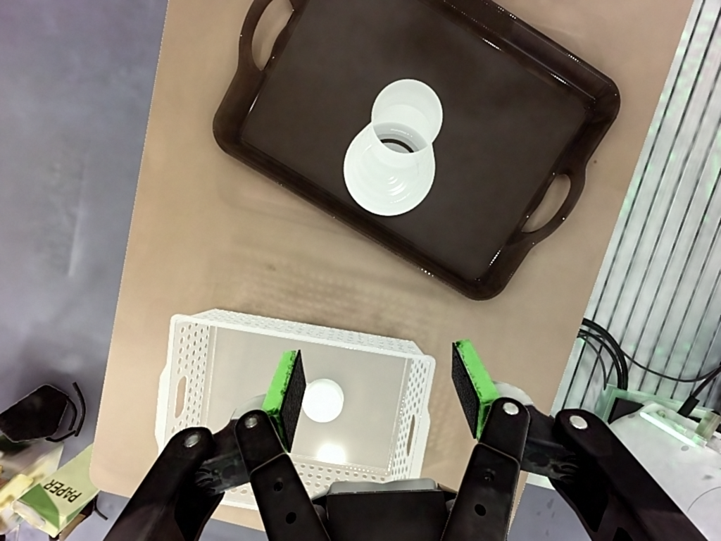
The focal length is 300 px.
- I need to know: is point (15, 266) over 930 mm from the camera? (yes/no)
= Yes
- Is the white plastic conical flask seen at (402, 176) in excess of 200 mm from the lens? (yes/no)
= Yes
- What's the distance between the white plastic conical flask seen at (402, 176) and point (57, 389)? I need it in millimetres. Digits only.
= 1914
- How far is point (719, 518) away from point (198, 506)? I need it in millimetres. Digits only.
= 609
